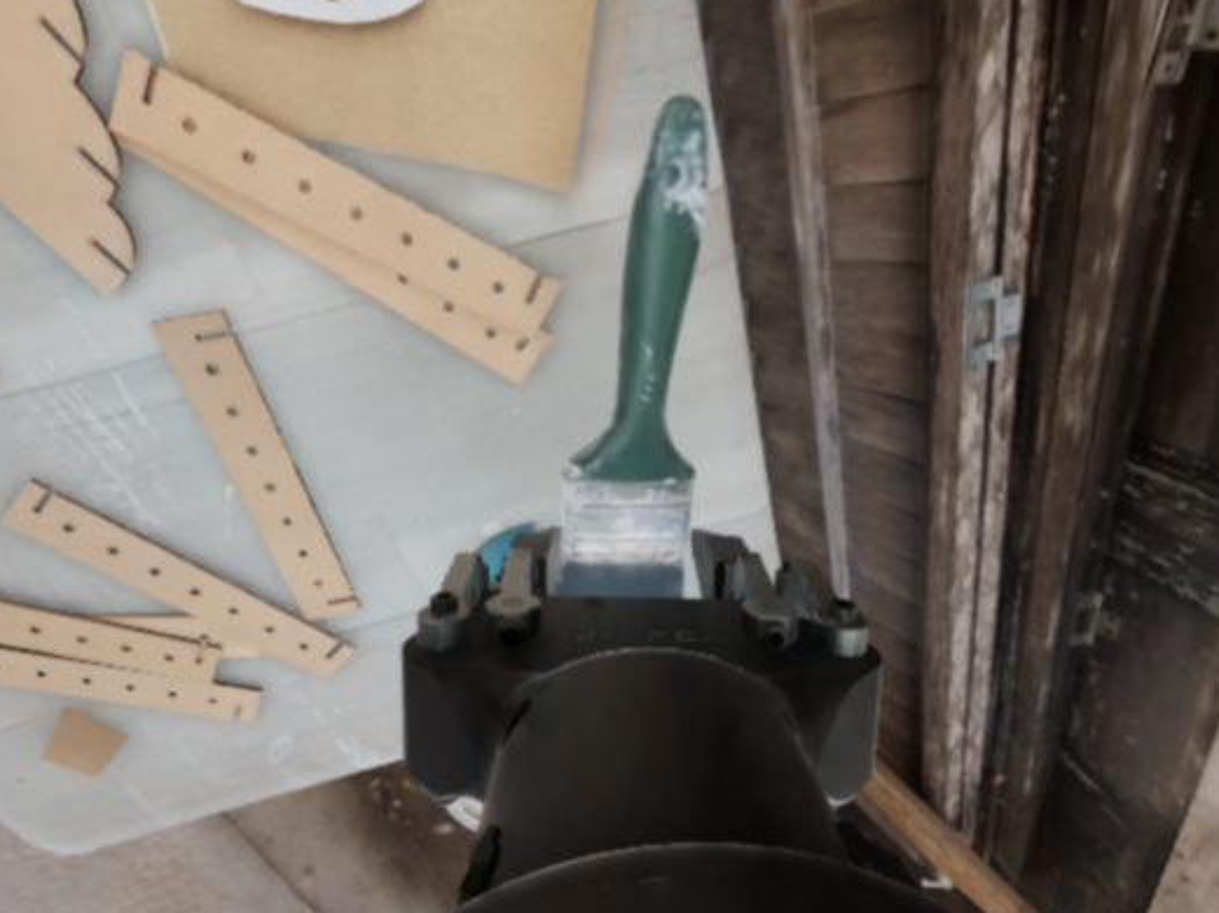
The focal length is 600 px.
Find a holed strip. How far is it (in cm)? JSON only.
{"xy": [249, 481], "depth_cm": 33.6}
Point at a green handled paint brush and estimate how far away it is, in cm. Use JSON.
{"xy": [649, 497], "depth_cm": 21.9}
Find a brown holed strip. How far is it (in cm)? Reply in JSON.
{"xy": [167, 586], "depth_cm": 35.8}
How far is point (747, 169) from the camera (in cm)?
72.4
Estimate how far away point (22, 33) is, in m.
0.23
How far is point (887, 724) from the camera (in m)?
0.97
